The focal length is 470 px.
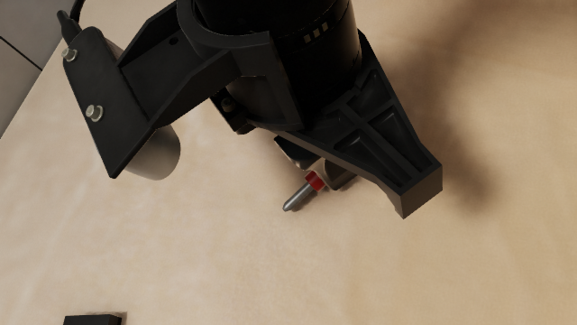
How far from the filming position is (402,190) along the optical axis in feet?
0.553

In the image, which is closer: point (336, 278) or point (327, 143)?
point (327, 143)

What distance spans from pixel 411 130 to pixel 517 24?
0.174 meters

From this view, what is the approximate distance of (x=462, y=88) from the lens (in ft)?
0.967

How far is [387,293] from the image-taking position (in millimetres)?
253

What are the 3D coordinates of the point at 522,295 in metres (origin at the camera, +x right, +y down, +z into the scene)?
(0.114, 0.065, 0.230)

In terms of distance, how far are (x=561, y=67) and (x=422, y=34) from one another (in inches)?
3.51

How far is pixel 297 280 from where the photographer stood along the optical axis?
0.274m

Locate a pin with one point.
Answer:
[296,199]

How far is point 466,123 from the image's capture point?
0.282 m

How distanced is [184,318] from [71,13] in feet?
0.603

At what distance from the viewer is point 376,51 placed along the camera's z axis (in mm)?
332

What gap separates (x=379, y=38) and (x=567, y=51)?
11.8 cm

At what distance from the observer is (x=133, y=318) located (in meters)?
0.301

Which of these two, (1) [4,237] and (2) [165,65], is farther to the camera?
(1) [4,237]

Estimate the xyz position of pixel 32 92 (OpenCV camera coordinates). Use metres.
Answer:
(-0.248, -0.068, 0.458)

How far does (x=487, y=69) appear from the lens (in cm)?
29.5

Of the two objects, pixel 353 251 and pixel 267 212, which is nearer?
pixel 353 251
